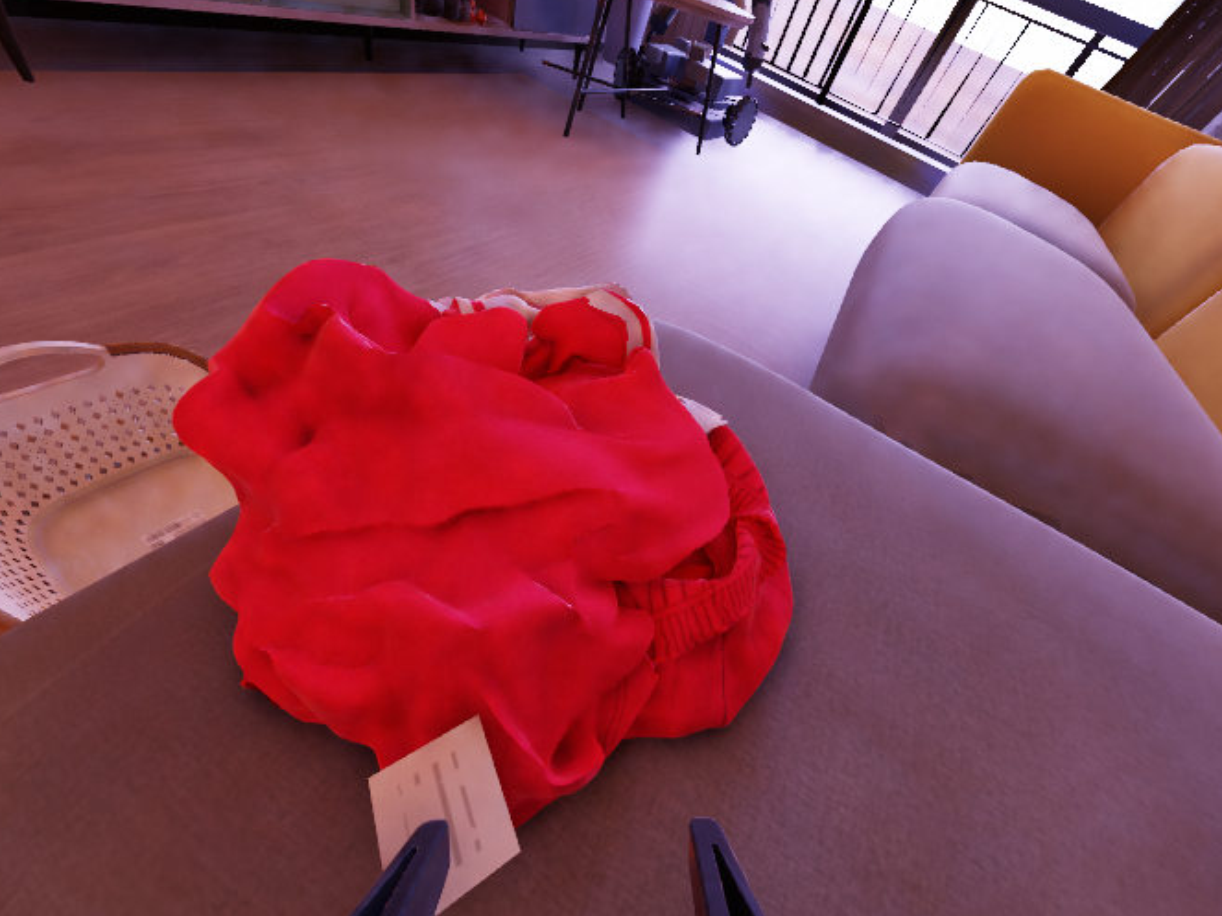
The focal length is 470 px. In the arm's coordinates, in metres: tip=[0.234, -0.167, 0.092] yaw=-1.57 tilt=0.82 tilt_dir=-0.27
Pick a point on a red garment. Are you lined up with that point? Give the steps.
Red garment: at (491, 686)
Spot straight below the gripper: (514, 846)
Gap right in the picture ≈ -0.017 m
Gap up in the picture ≈ 0.033 m
Picture right, in the arm's axes = (cos(yaw), sin(yaw)) = (cos(-1.57), sin(-1.57)) = (0.001, -1.000)
Picture up, in the arm's axes = (-sin(yaw), cos(yaw)) = (1.000, 0.001)
Move = gap right × picture right + gap up × picture up = -0.017 × (0.001, -1.000) + 0.033 × (1.000, 0.001) = (0.033, 0.017) m
Goal = tip + move = (0.234, -0.167) + (0.033, 0.017) = (0.267, -0.150) m
Length of the move = √(0.033² + 0.017²) = 0.037 m
Lined up (within 0.02 m)? 0.037 ≥ 0.02, so no
